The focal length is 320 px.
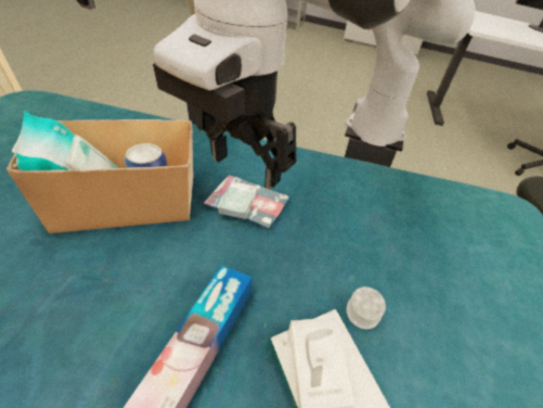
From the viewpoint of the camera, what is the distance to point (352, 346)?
453 millimetres

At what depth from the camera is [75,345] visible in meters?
0.484

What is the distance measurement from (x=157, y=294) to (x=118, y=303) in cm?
5.3

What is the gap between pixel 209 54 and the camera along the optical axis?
0.283 metres

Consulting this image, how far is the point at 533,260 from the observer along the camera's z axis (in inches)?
23.53

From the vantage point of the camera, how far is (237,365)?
46.3 cm

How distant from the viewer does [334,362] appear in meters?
0.411

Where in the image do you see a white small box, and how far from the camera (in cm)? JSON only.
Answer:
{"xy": [324, 382], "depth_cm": 39.5}

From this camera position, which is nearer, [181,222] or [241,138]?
[241,138]

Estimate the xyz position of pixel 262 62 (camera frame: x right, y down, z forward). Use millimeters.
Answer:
(-5, -139, 313)

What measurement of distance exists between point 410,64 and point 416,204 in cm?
34.0

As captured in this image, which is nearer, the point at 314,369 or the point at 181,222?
the point at 314,369

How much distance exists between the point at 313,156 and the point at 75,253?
1.715 feet

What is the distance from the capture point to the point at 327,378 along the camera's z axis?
39.8 cm

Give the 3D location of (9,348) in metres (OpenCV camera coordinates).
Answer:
(-0.332, 0.188, 0.482)

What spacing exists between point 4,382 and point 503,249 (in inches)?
33.57

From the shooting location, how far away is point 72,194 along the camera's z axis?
0.555m

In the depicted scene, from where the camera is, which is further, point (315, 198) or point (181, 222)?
point (315, 198)
